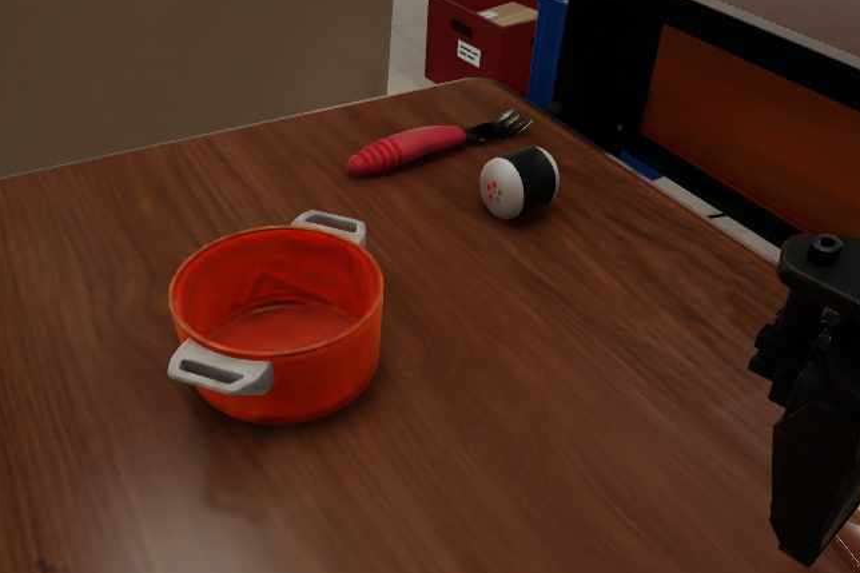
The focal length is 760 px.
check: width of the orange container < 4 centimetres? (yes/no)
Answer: no
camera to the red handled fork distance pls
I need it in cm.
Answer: 45.6 centimetres
